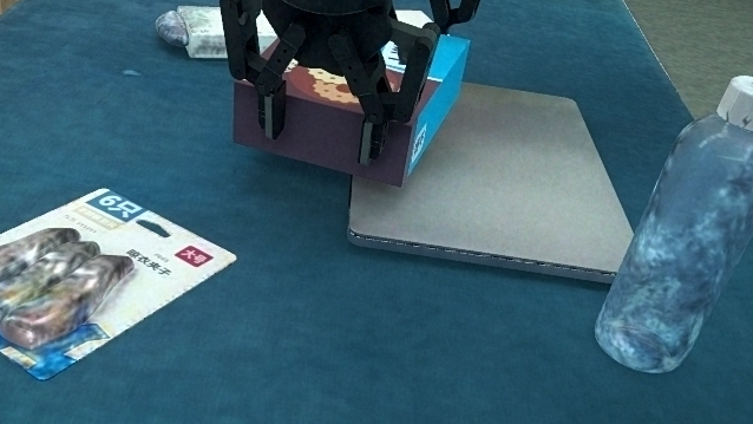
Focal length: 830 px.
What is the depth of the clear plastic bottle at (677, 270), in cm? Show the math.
Physical size: about 15.4 cm
Edges: (634, 369), (740, 127)
Apparent size = sqrt((740 - 634)^2 + (369 - 127)^2) = 264 px
Distance from the camera = focal length * physical size / apparent size = 830 * 15.4 / 264 = 48.4 cm
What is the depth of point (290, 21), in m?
0.51
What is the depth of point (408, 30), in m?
0.49
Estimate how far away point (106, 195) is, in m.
0.60
